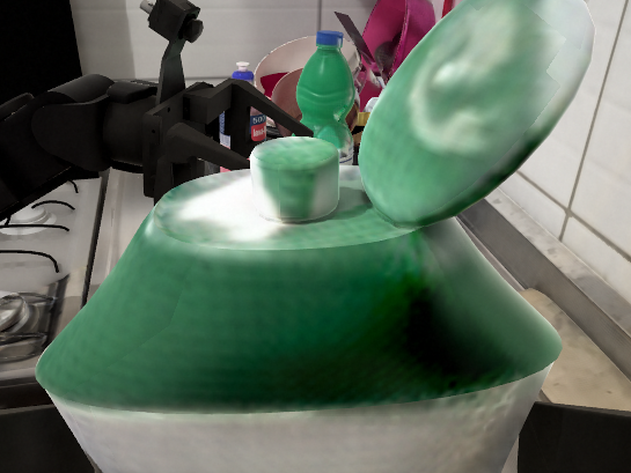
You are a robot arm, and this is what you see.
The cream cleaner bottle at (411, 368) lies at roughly 8 cm from the camera.
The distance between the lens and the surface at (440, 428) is 8 cm.
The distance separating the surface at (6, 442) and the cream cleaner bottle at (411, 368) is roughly 5 cm.
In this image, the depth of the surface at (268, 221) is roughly 8 cm.
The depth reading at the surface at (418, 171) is 7 cm.
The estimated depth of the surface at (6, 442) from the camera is 8 cm.
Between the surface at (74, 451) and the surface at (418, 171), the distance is 7 cm.
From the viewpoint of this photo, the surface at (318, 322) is 7 cm away.
